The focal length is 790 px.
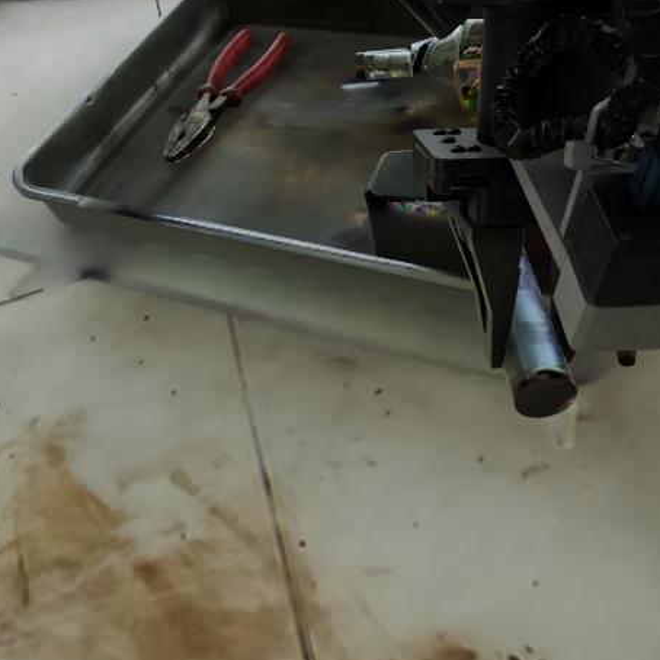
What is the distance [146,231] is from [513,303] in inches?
13.16

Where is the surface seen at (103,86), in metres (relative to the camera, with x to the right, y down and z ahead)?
(-0.190, -0.204, 0.661)

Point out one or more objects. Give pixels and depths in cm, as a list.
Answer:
- red handled pliers (183, 134): 65.8 cm

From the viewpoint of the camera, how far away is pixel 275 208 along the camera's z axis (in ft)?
1.964

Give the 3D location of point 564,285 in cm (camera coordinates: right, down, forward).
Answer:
(7.5, -1.4, 25.4)

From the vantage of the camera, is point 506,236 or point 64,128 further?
point 64,128

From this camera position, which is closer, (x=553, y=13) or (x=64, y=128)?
(x=553, y=13)

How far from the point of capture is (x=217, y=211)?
608 millimetres

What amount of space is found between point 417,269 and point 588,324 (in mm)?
231

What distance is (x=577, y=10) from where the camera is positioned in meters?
0.285

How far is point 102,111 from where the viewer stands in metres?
0.664

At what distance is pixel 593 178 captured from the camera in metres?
0.237

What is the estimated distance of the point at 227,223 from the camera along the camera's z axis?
598mm

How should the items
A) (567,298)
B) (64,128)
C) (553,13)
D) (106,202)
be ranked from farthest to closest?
(64,128) → (106,202) → (553,13) → (567,298)

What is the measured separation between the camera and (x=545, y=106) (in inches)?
11.37

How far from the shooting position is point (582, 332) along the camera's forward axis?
0.801 feet

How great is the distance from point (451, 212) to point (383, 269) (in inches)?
5.37

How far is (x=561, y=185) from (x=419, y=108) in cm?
39.6
